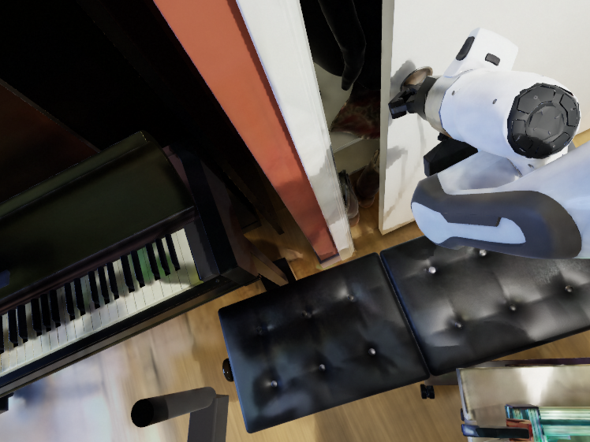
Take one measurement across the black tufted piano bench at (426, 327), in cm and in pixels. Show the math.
Physical size ≈ 34.8 cm
Edge pixels: (401, 242), (441, 374)
Apparent size = √((441 − 401)² + (374 − 242)²) = 138 px
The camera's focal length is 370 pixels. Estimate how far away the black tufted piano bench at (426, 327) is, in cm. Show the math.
Depth = focal length × physical size / apparent size = 370 × 34.8 / 138 = 93.3 cm
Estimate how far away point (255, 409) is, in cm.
97.7
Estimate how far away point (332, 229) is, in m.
1.129
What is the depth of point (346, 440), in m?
1.342
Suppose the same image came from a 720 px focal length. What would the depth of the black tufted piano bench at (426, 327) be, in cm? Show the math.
Depth = focal length × physical size / apparent size = 720 × 34.8 / 138 = 181.6 cm
